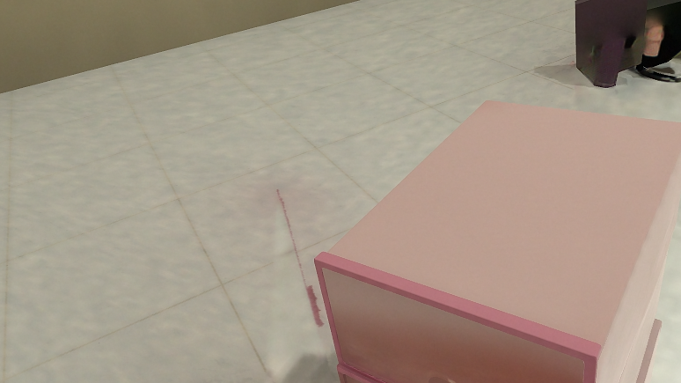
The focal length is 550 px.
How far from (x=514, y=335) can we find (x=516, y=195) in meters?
0.144

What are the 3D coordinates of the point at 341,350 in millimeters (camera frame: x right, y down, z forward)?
(1, 131, 461)

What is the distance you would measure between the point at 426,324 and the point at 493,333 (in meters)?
0.051

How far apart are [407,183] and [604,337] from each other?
21.6 centimetres

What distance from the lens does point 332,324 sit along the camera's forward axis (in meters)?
0.447

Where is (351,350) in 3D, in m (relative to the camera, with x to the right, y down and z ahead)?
(0.009, 0.128, 0.451)

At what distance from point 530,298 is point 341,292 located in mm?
139

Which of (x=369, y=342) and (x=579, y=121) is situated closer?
(x=369, y=342)

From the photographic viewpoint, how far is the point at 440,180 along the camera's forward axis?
1.563 feet

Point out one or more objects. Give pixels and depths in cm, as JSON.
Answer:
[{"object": "pink box", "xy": [497, 221], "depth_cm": 41.4}]

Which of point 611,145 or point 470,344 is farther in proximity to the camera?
point 611,145

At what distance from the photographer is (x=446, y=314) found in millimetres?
356

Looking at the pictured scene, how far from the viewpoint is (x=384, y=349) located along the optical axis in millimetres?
421

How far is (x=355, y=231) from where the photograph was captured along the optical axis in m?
0.437

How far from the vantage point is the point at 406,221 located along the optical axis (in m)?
0.436

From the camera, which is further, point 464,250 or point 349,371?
point 349,371

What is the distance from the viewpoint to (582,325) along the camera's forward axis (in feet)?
1.041

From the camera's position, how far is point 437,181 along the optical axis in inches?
18.74
